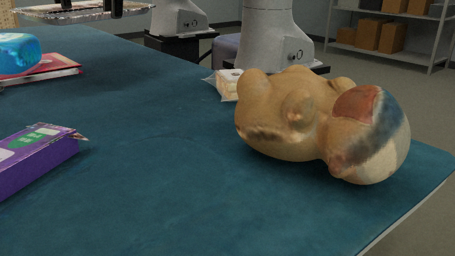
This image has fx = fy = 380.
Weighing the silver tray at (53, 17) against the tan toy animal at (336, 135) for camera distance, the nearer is the tan toy animal.
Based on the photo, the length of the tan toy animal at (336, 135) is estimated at 0.206m.
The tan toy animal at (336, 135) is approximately 0.109m in width.
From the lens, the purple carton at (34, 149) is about 0.454m away.
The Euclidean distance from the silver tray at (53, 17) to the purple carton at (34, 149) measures 0.324m.
